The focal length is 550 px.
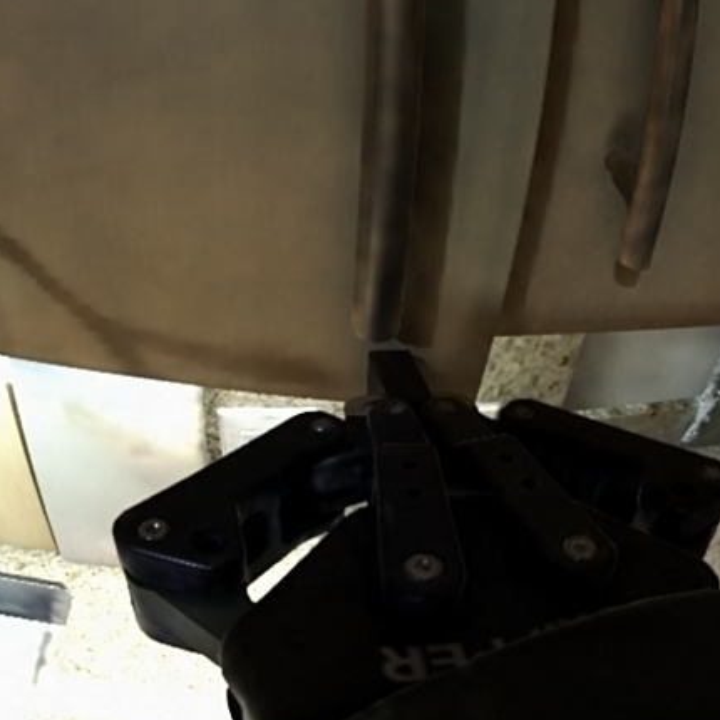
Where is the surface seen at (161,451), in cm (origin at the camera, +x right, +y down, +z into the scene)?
(-23.2, 11.3, 61.9)

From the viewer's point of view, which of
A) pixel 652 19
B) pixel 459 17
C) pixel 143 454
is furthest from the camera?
pixel 143 454

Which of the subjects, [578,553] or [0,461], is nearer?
[578,553]

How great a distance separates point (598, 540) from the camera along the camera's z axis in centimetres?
8.0

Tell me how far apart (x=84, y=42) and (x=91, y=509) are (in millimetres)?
676

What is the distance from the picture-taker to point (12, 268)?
16.3cm

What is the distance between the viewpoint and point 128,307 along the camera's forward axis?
0.557 feet

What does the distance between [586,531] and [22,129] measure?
0.576 feet

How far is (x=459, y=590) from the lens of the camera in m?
0.073

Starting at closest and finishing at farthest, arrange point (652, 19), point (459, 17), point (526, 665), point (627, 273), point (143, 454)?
1. point (526, 665)
2. point (459, 17)
3. point (652, 19)
4. point (627, 273)
5. point (143, 454)

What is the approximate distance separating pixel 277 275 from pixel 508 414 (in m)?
0.077

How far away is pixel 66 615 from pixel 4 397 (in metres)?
0.418

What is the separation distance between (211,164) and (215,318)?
51mm

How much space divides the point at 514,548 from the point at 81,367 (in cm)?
16.7

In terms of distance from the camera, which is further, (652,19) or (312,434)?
(652,19)

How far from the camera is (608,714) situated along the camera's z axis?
3.4cm

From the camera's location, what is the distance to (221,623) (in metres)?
0.079

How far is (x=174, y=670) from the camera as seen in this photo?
612 millimetres

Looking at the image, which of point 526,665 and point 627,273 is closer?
point 526,665

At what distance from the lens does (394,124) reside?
100mm

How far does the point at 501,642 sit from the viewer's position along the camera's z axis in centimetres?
7.0

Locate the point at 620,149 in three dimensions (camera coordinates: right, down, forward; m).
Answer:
(0.099, -0.074, 0.179)

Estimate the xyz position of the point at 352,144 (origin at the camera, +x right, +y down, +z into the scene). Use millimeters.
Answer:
(-1, -55, 134)
